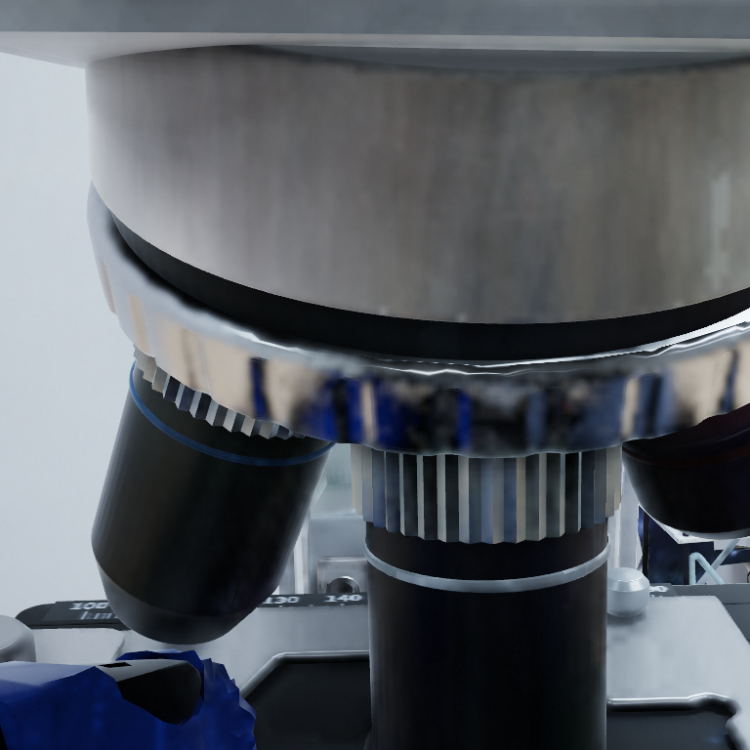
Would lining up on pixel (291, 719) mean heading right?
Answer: nope
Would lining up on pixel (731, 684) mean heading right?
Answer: yep
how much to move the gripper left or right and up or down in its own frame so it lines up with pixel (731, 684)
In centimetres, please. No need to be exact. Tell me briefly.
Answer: Move 3 cm right and 2 cm down.
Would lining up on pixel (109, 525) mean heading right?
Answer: nope
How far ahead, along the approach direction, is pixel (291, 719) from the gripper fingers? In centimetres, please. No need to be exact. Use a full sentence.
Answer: In the pointing direction, the distance still to close between the jaws and pixel (291, 719) is 4 cm.
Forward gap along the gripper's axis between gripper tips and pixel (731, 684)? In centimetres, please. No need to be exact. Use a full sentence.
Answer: Depth-wise, along the approach, pixel (731, 684) lies in front of the fingers by 5 cm.
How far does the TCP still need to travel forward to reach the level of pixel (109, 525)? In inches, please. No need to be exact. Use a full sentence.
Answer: The approach depth from the fingertips to pixel (109, 525) is about 1 in.
